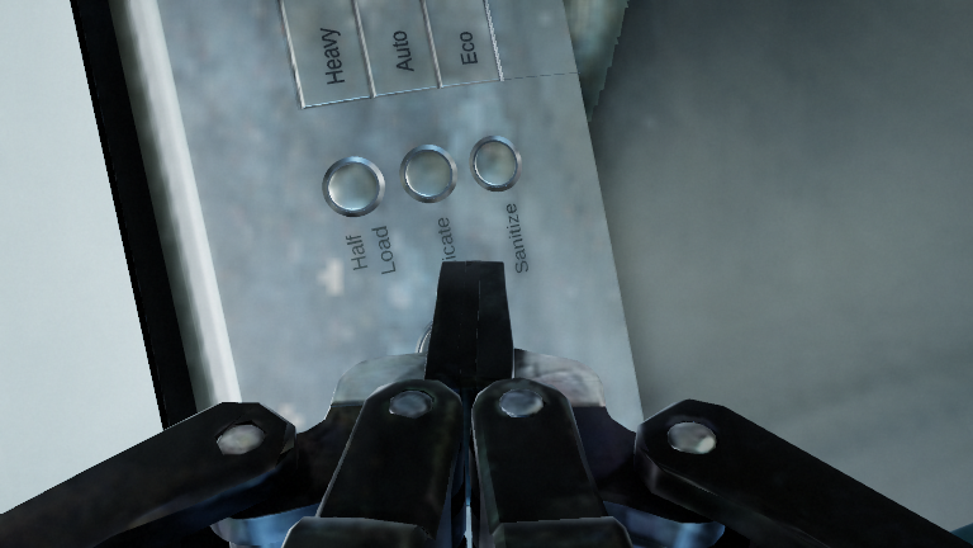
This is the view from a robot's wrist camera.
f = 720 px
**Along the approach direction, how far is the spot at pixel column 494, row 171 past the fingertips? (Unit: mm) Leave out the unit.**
42

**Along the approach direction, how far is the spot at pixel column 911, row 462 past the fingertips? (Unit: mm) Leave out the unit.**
65

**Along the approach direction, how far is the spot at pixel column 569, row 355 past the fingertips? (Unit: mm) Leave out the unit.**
29

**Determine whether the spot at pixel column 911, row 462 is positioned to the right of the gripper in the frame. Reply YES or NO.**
YES

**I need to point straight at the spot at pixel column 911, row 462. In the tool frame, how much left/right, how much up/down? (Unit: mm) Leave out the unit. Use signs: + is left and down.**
[-138, 92]

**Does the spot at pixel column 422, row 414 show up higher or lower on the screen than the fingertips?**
lower

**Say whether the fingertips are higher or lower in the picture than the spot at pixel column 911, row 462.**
higher

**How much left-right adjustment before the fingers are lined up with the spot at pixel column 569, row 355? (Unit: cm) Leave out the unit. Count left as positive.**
-2.2

